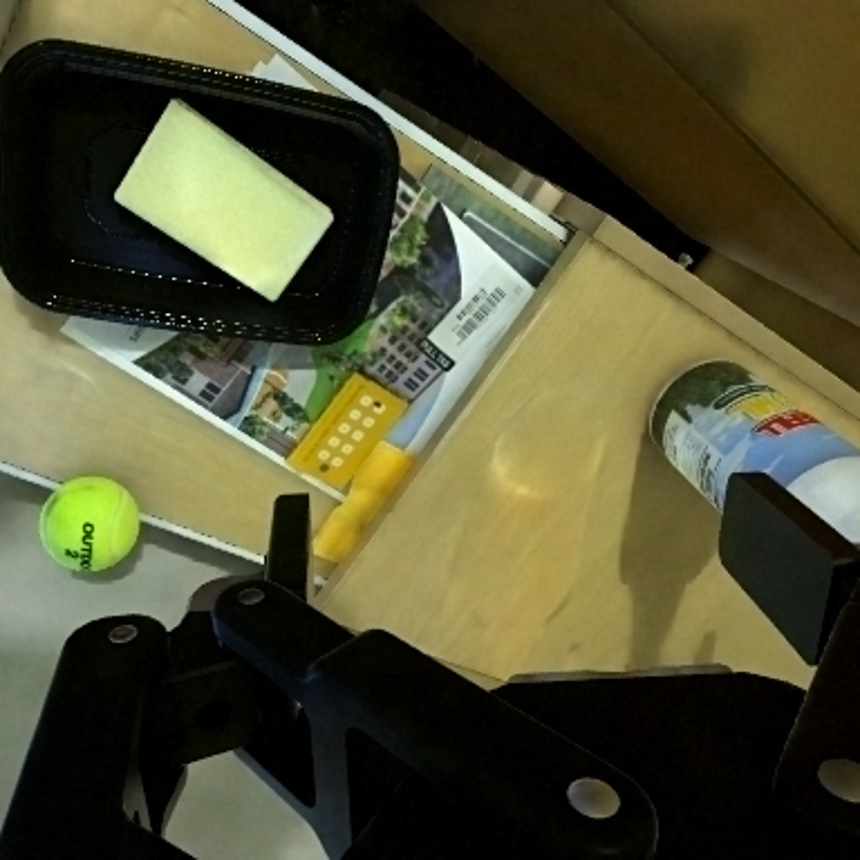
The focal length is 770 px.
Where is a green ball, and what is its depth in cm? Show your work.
Position in the image: (77, 538)
Edge pixels: (40, 524), (138, 524)
Span in the image = 138 - 40 = 98 px
Physical span ~ 6.4 cm
Distance = focal length * physical span / span in the image = 770 * 6.4 / 98 = 50.3 cm
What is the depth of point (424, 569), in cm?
62.4
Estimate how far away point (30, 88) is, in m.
0.414
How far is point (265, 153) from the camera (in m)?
0.473
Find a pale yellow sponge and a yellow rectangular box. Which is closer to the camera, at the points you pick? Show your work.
Pale yellow sponge: pixel (225, 211), depth ~ 46.2 cm
Yellow rectangular box: pixel (368, 417), depth ~ 57.3 cm
Compare the depths: 46.2 < 57.3
Answer: pale yellow sponge
